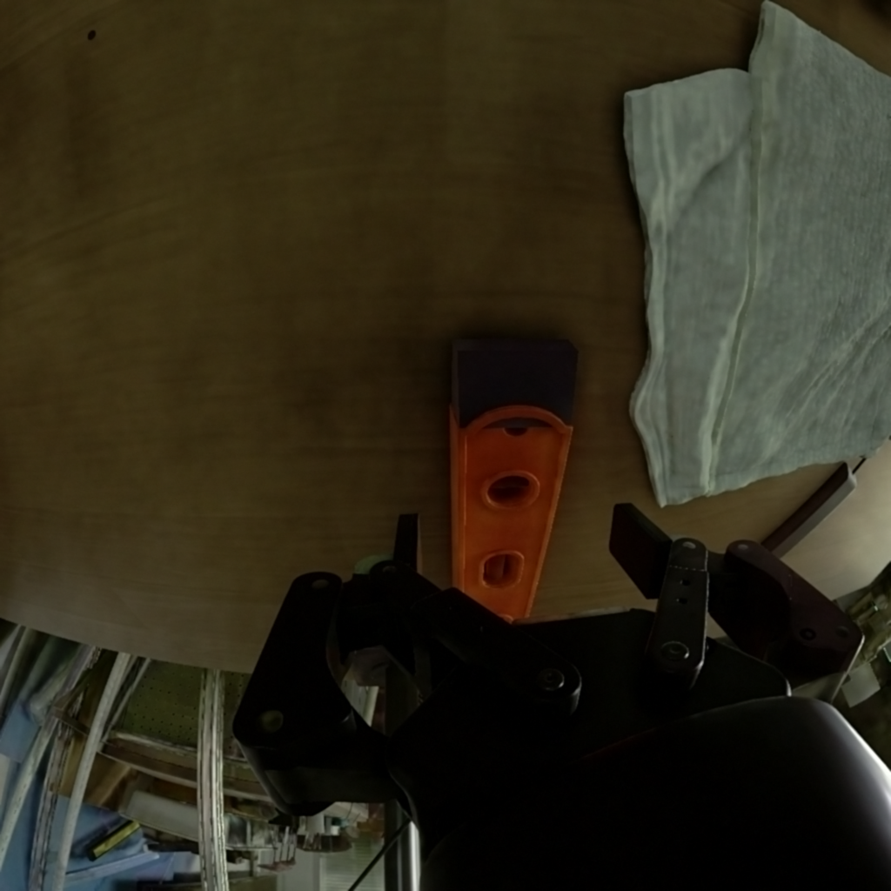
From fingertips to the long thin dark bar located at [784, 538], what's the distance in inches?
Straight-line range from the fingertips to the long thin dark bar located at [784, 538]: 8.9 inches.

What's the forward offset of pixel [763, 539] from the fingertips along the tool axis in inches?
Looking down the gripper's axis, the fingertips are behind pixel [763, 539] by 2.4 inches.

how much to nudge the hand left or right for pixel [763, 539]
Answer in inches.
The left/right gap between the gripper fingers and pixel [763, 539] measures 8.1 inches right.

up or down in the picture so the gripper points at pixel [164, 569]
Per the wrist feed, pointing the jaws at pixel [164, 569] needs a move down.

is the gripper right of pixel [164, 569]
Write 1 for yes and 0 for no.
1

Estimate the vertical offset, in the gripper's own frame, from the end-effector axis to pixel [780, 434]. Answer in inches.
In the wrist camera image, the vertical offset of pixel [780, 434] from the gripper's pointing line is 1.3 inches up.

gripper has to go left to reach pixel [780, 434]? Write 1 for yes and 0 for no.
0

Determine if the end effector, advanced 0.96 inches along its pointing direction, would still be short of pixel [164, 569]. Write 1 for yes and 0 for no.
1

